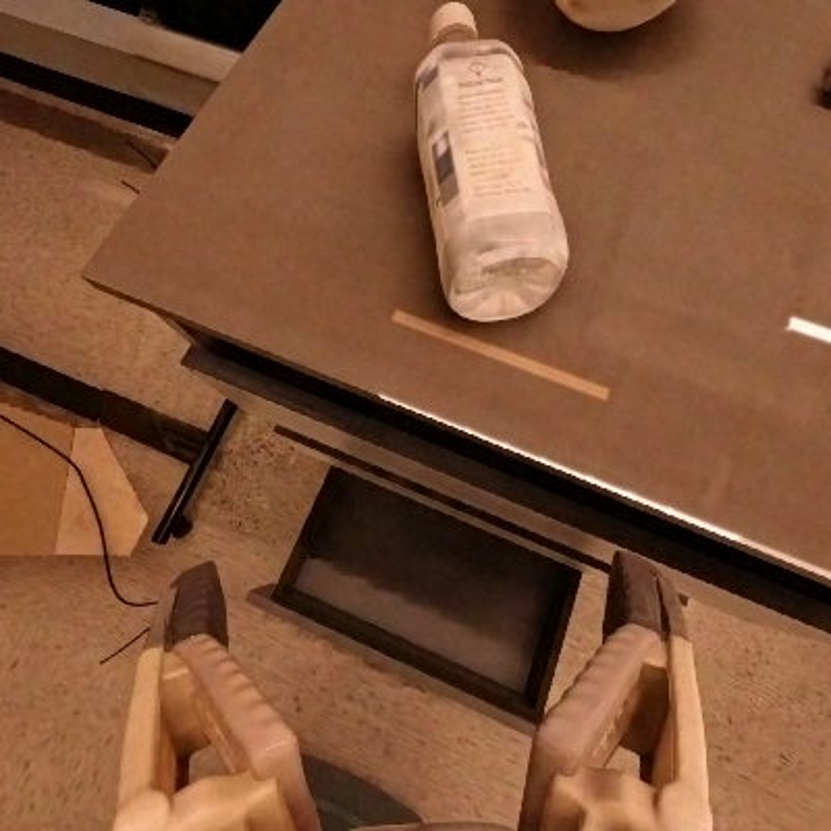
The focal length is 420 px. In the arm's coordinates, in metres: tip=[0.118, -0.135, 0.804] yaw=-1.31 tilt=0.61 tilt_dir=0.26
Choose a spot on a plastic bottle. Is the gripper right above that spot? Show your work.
Plastic bottle: pixel (512, 200)
Spot straight below the gripper: (414, 539)
Error right in the picture ≈ 0.046 m
Error up in the picture ≈ 0.155 m
Picture right, in the arm's axes = (cos(yaw), sin(yaw)) = (cos(-1.31), sin(-1.31)) = (0.258, -0.966)
Picture up, in the arm's axes = (-sin(yaw), cos(yaw)) = (0.966, 0.258)
Move = error right · picture right + error up · picture up = 0.046 · (0.258, -0.966) + 0.155 · (0.966, 0.258) = (0.162, -0.004) m
New position = tip + move = (0.118, -0.135) + (0.162, -0.004) = (0.280, -0.139) m
Length of the move = √(0.162² + (-0.004)²) = 0.162 m
Lined up (within 0.02 m)? 0.162 ≥ 0.02, so no
